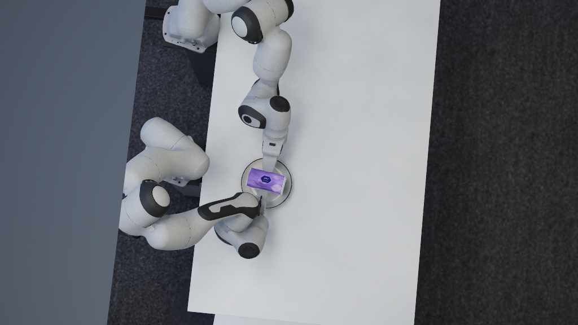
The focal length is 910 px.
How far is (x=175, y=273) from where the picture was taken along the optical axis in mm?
3978

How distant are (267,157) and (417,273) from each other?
0.681 metres

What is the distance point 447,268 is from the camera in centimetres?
399.0

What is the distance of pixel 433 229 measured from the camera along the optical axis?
401.1 cm

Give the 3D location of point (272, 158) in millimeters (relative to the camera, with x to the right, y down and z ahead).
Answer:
(-57, -13, 3119)

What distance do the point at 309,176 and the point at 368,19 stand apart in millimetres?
622

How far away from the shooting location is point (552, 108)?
4084 millimetres

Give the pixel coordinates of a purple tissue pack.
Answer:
(260, 179)

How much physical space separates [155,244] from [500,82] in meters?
2.013

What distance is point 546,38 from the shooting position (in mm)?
4124

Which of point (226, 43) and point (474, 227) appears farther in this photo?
point (474, 227)

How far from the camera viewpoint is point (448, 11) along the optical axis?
13.570 feet

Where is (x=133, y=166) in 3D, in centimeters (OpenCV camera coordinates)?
(-46.8, 1.3, 275.0)

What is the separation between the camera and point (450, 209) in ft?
13.199

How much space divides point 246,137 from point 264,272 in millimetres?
490

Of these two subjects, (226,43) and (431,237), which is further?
(431,237)

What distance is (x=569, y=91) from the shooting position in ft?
13.432

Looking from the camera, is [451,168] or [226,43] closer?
[226,43]
